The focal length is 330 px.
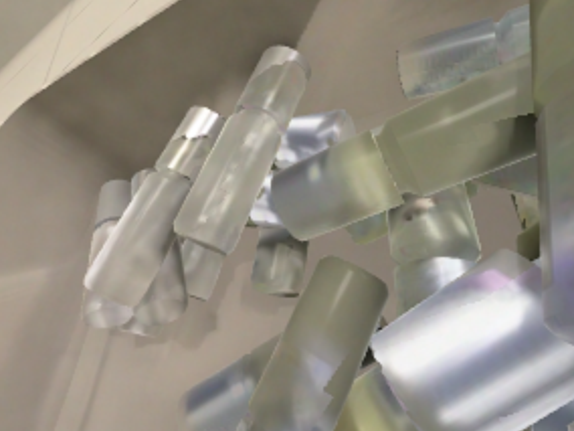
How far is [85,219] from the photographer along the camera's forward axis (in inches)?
7.27

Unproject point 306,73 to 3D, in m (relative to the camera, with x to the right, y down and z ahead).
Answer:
(0.006, -0.051, 0.112)

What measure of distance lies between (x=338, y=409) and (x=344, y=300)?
0.023 meters

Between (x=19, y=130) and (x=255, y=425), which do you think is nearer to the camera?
(x=255, y=425)

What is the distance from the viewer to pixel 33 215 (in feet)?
0.531

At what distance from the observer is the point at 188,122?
0.115 metres

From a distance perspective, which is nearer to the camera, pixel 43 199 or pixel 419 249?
pixel 419 249

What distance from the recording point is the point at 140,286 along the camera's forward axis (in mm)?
105

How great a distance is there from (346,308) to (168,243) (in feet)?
0.206

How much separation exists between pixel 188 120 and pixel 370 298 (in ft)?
0.277

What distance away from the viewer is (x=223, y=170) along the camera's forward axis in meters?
0.095

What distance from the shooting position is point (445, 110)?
0.067 meters

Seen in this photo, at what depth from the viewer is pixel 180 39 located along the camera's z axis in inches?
4.69

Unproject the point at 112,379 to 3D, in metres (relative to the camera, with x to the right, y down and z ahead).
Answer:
(-0.084, 0.075, 0.159)

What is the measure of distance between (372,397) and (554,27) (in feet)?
0.275

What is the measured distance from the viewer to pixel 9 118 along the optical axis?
6.00 inches

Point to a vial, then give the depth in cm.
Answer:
(213, 209), 9.1 cm

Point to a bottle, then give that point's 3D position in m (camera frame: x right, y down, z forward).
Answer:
(350, 302), at (0.014, 0.019, 0.082)

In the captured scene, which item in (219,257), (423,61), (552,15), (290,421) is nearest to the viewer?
(552,15)
